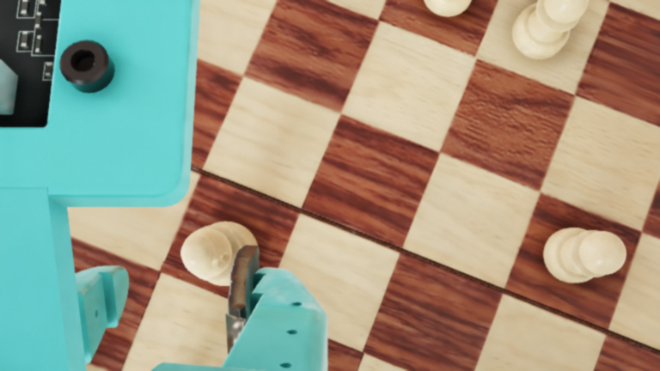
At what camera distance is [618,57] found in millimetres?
203

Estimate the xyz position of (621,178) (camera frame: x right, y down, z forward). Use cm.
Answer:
(8.4, -0.2, 19.9)

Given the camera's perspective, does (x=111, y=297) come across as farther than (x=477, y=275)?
No

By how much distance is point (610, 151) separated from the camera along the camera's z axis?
200 millimetres

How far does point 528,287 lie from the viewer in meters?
0.195

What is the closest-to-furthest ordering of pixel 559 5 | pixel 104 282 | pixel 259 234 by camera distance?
pixel 104 282 → pixel 559 5 → pixel 259 234

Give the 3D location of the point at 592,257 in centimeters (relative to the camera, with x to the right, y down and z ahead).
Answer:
(6.4, 1.7, 16.9)

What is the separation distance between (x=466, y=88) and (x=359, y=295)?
68mm

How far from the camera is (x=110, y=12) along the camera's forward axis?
5.6 centimetres

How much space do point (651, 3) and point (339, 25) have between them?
0.305 feet

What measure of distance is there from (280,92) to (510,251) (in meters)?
0.080

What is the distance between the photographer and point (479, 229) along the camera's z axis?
0.197m

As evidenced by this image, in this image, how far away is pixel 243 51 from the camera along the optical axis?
203 mm

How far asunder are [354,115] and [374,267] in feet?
0.145

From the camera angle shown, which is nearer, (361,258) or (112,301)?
(112,301)

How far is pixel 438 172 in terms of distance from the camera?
7.83 inches

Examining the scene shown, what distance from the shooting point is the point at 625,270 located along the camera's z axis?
19.5cm
